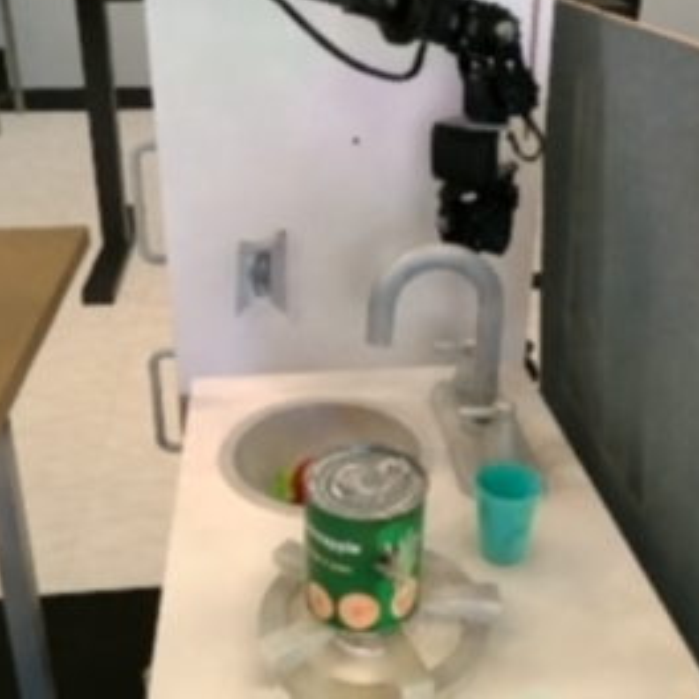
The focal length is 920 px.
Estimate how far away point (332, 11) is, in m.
0.691
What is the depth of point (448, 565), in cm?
55.8
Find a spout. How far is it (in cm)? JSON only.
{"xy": [387, 300], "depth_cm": 63.7}
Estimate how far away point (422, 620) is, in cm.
51.5
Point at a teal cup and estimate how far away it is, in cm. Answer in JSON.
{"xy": [507, 501], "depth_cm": 54.7}
